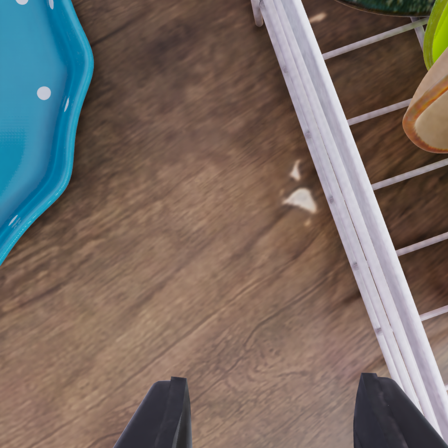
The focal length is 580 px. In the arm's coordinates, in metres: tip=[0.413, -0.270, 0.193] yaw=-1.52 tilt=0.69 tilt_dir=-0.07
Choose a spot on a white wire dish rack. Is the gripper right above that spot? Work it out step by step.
White wire dish rack: pixel (278, 9)
Going straight down, the gripper lands at: (225, 319)
Offset right in the image: about 0.012 m
Offset up in the image: about 0.108 m
Image right, in the arm's axes = (cos(yaw), sin(yaw)) = (cos(-1.52), sin(-1.52)) = (0.051, -0.999)
Image up, in the arm's axes = (-sin(yaw), cos(yaw)) = (0.999, 0.051)
Move = offset right * image right + offset up * image up = 0.012 * (0.051, -0.999) + 0.108 * (0.999, 0.051) = (0.109, -0.006) m
New position = tip + move = (0.413, -0.270) + (0.109, -0.006) = (0.522, -0.276) m
Length of the move = sqrt(0.109^2 + (-0.006)^2) = 0.109 m
Lined up (within 0.02 m)? 0.109 >= 0.02, so no
